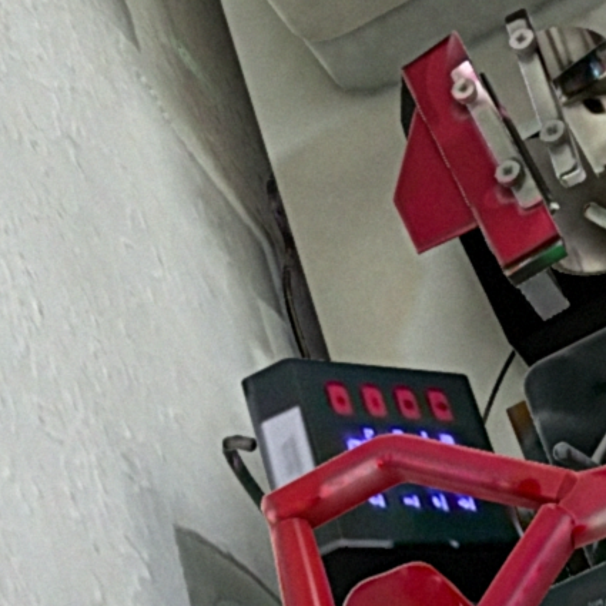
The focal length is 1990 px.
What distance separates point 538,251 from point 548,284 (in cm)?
7.5

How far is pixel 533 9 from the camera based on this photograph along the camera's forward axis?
1335 millimetres

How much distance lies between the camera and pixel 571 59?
1128mm

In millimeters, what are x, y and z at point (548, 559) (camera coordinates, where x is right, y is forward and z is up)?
(91, 733, -95)

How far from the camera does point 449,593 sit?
0.81 m

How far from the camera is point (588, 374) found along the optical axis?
38.66 inches

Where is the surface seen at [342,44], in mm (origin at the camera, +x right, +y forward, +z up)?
(27, 1323, 169)

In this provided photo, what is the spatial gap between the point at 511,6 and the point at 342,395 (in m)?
0.48

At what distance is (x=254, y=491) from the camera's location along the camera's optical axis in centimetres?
98.1

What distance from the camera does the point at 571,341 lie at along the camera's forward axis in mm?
1189

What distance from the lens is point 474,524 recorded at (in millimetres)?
908

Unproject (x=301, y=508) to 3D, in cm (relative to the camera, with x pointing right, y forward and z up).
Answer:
(-0.1, 78.7, -8.1)

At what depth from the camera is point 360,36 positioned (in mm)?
1318

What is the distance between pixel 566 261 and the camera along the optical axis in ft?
3.74
